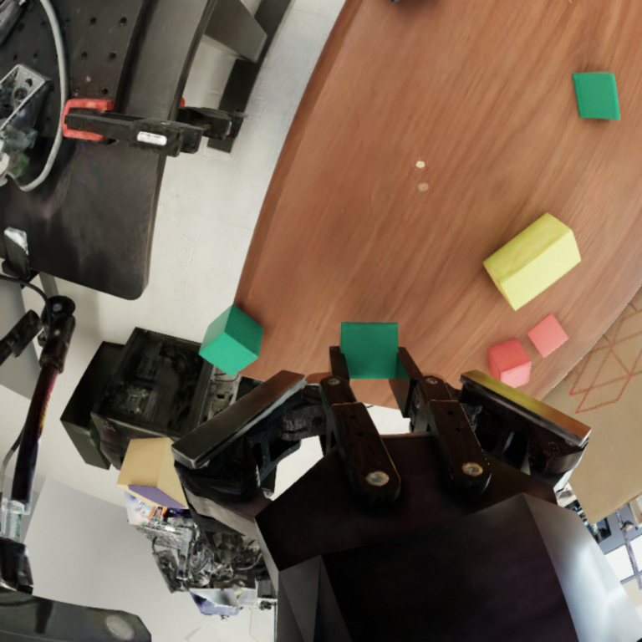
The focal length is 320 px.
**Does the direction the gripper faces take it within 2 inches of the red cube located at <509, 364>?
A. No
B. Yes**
A

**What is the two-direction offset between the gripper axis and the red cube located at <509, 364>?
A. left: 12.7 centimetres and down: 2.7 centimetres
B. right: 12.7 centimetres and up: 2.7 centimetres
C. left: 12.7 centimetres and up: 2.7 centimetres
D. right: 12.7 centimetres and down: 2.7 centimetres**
D

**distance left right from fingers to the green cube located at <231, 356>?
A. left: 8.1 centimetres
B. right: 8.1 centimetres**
A

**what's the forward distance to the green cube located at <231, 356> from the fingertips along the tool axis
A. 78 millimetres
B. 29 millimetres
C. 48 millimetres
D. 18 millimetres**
B

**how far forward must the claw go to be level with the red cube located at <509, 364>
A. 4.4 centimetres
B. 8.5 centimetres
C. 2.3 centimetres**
A

